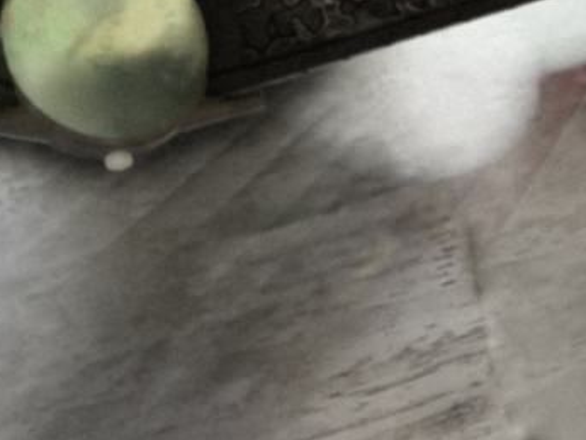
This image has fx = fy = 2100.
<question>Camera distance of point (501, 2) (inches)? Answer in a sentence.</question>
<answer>That's 15.2 inches.</answer>
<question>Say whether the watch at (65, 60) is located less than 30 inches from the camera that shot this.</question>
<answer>Yes.</answer>
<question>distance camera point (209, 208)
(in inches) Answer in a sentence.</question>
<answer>That's 16.0 inches.</answer>
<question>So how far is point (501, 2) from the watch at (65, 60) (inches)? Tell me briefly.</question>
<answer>Close to 3.2 inches.</answer>
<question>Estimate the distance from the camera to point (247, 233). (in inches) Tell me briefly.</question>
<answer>Looks like 16.0 inches.</answer>
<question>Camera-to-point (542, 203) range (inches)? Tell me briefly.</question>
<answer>Close to 16.9 inches.</answer>
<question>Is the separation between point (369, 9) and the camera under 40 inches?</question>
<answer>Yes.</answer>
